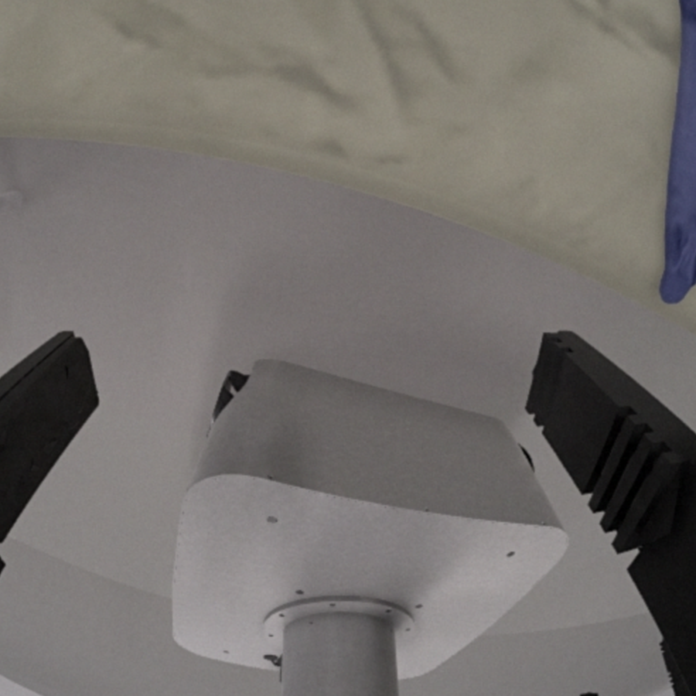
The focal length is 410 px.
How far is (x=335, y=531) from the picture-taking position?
453 millimetres

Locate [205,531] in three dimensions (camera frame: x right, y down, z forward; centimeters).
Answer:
(-17.3, 22.4, 45.2)

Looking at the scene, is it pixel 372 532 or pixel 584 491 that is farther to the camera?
pixel 372 532

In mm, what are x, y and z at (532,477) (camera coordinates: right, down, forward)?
(286, 201, 576)

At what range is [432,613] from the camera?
22.11 inches

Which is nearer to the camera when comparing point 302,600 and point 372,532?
point 372,532

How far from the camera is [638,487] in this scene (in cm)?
4.2

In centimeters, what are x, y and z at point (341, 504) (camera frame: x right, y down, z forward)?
(-0.7, 17.1, 43.2)

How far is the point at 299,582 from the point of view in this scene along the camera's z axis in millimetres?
503

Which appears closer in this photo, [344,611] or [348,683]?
[348,683]

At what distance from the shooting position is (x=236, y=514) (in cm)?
43.7

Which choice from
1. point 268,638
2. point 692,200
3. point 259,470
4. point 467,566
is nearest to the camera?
point 692,200

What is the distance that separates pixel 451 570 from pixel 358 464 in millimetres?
215

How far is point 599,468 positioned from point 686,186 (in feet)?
0.57

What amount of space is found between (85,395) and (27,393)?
0.02m

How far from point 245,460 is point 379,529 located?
176 mm

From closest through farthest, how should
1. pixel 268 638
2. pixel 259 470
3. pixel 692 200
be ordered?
1. pixel 692 200
2. pixel 259 470
3. pixel 268 638

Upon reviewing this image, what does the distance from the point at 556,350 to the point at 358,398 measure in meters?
0.56

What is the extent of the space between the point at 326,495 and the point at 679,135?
42.9 centimetres

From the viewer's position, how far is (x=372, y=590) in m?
0.52

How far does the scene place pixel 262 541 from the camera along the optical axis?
46.0cm

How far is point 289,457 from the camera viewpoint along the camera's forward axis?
1.492ft

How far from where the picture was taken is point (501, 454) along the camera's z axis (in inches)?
23.80
